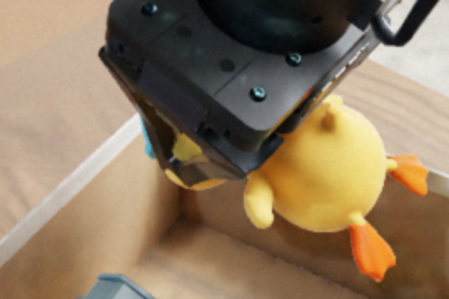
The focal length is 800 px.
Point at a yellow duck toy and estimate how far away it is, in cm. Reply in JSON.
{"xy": [349, 159], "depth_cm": 29.1}
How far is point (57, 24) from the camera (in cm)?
65.3
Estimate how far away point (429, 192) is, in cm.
37.2
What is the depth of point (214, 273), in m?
0.45
